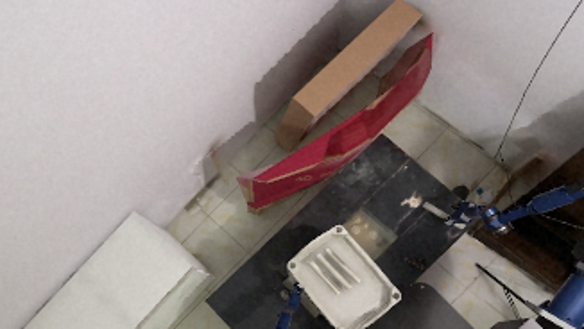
Prompt: Do you think the red cardboard box at (344,140) or the point at (36,58) is closer to the camera? Tell me briefly.
Response: Looks like the point at (36,58).

Prompt: Say which is more distant from the camera: the point at (409,24) or the point at (235,16). Answer in a sentence.
Response: It would be the point at (409,24).

Prompt: Determine whether the point at (146,24) is positioned at a distance of less than 3 metres from the camera.
Response: Yes.

Prompt: From the camera's point of view, is the point at (172,219) or the white tray at (357,303) farther away? Answer in a sentence.
Response: That's the point at (172,219).

Prompt: whats closer to the camera the point at (382,16) or the point at (128,170)
Answer in a sentence.
Response: The point at (128,170) is closest.

